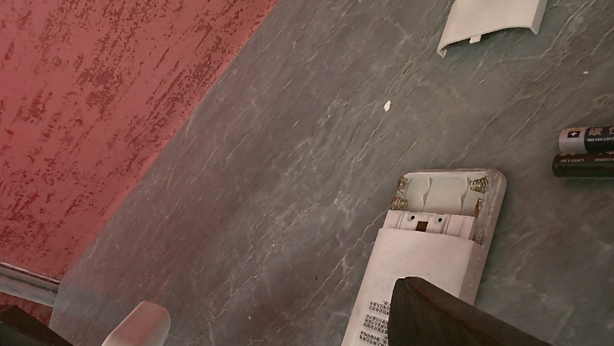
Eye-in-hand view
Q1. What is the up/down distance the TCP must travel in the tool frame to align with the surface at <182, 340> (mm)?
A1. down: 220

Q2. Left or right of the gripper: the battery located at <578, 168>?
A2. right

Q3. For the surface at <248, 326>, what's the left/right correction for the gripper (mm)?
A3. right: 20

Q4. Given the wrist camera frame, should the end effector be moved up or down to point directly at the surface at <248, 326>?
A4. down

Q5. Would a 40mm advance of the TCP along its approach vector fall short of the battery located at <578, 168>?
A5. yes

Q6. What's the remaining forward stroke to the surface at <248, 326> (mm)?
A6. 177

